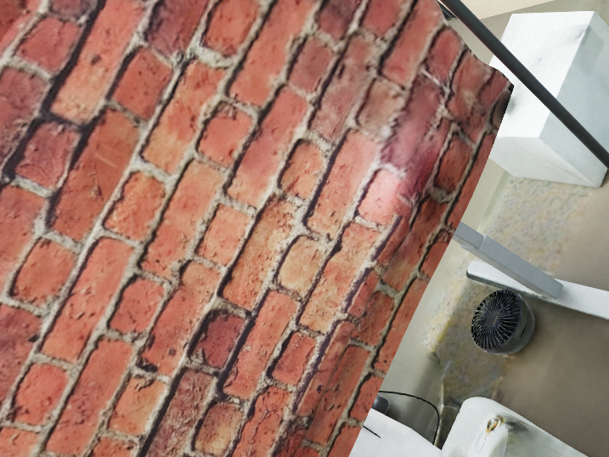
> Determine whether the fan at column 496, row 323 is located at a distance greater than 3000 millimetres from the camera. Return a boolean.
False
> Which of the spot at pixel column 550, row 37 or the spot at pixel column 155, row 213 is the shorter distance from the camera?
The spot at pixel column 155, row 213.
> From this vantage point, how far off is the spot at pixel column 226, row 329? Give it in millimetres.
Roughly 900 millimetres.
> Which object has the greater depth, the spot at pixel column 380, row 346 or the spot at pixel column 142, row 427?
The spot at pixel column 380, row 346.
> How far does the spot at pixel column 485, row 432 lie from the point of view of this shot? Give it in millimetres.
Roughly 1465 millimetres.
